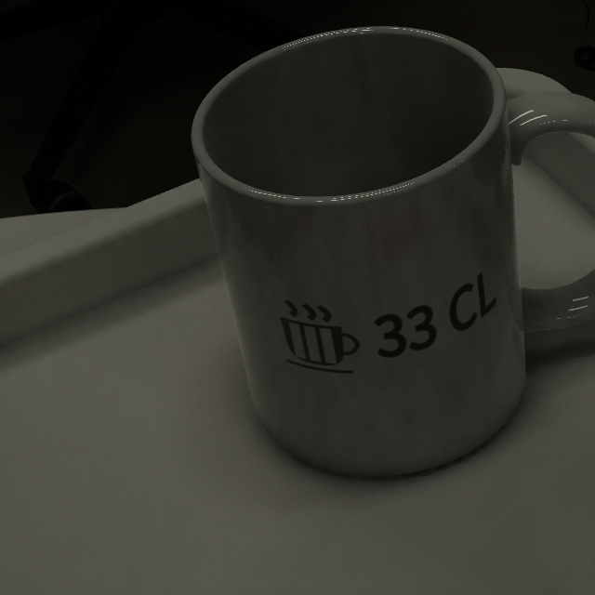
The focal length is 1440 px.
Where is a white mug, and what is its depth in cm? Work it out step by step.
Position in the image: (383, 323)
Edge pixels: (370, 27), (471, 450)
Apparent size = √((471 − 370)² + (450 − 27)²) = 435 px
Real size ≈ 12.0 cm
Depth = focal length × real size / apparent size = 1440 × 12.0 / 435 = 39.7 cm
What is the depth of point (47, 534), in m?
0.404
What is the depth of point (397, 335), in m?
0.365
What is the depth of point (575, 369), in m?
0.421
